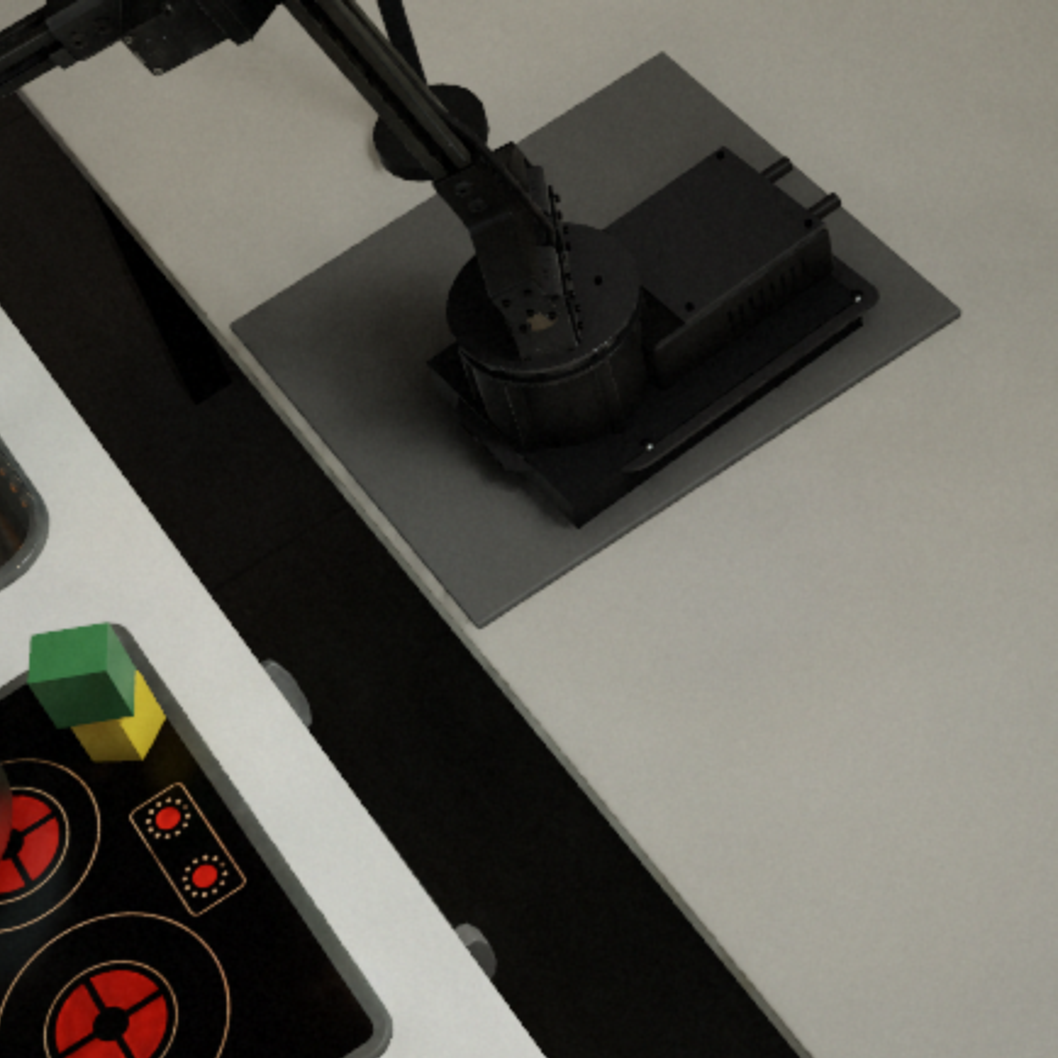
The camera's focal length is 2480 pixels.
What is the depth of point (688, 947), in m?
1.637
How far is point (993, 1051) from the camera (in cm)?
109.4
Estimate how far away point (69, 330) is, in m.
2.122
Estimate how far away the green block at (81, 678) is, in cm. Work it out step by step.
True size ~ 4.6 cm
Endpoints: (73, 626), (89, 723)
Size in pixels = sqrt((89 - 73)**2 + (723 - 626)**2) = 98 px
Depth = focal length * true size / size in pixels = 2480 * 4.6 / 98 = 116.4 cm
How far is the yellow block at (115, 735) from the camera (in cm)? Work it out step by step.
True size ~ 4.0 cm
Endpoints: (90, 757), (155, 702)
Size in pixels = sqrt((155 - 90)**2 + (757 - 702)**2) = 85 px
Depth = focal length * true size / size in pixels = 2480 * 4.0 / 85 = 116.7 cm
